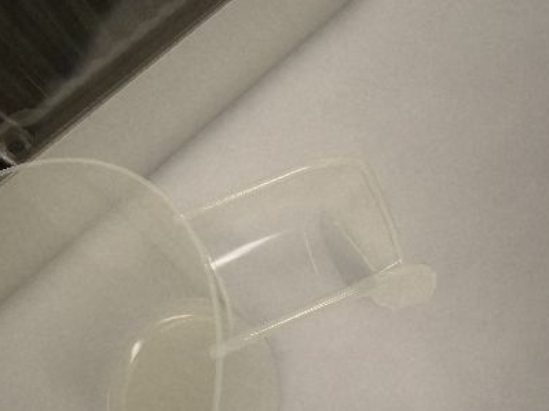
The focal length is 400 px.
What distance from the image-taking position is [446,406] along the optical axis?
124 mm

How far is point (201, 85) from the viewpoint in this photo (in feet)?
0.583

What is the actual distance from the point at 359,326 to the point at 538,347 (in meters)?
0.054

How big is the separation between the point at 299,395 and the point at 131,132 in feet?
0.399

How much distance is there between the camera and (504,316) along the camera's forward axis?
0.132 metres

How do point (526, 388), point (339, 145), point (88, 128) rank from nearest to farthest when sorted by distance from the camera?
point (526, 388) < point (88, 128) < point (339, 145)

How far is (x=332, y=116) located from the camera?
0.183m

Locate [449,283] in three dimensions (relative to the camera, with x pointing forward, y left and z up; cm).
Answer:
(14.0, -6.0, -2.7)

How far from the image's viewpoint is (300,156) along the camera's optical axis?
177 millimetres

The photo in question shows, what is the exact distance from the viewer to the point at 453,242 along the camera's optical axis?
0.146m

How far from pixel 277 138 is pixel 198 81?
1.69 inches

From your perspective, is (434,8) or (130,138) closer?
(130,138)

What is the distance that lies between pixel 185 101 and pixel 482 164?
12.6 cm

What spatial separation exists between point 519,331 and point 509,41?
0.418 feet

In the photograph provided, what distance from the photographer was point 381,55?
19.4 centimetres

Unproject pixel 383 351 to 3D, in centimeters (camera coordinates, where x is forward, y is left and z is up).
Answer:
(13.4, -3.6, -4.9)

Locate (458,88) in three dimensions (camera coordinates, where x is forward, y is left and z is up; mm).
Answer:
(176, -79, 51)

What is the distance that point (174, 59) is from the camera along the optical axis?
0.160 metres

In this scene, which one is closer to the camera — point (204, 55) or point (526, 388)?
point (526, 388)

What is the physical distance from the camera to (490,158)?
158 mm

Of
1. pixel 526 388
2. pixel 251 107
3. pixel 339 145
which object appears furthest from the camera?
pixel 251 107

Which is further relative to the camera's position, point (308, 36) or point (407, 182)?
point (308, 36)

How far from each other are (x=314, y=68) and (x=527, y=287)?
13.2 centimetres
